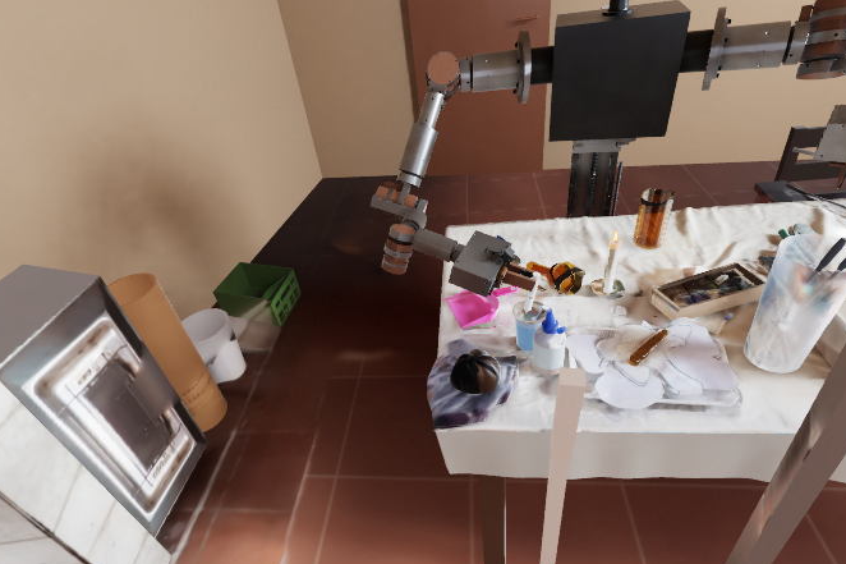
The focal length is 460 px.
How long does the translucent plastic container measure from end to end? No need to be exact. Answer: 26 cm.
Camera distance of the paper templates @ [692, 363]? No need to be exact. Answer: About 91 cm from the camera.
